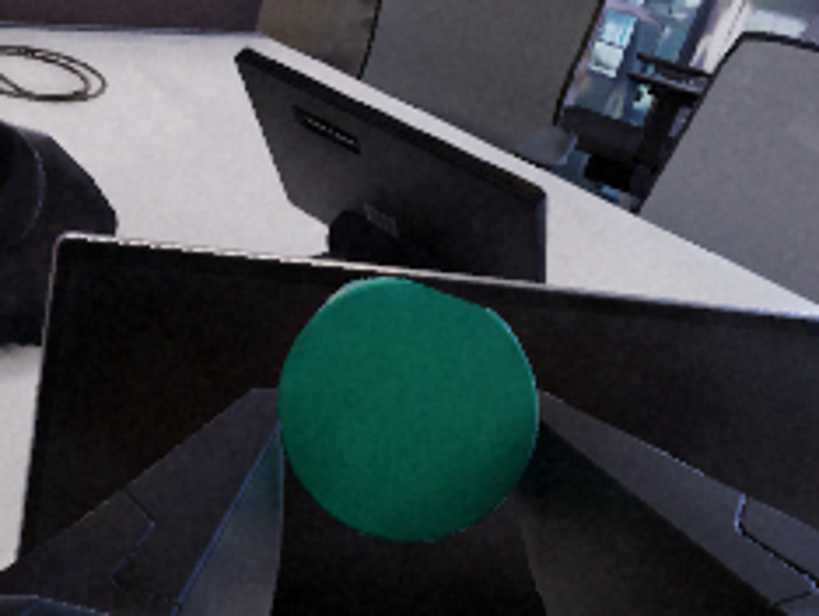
> How wide is the green cylinder, so I know how far to open the claw?
1.1 in.
> How far back from the lens is the green cylinder?
3.6 in.
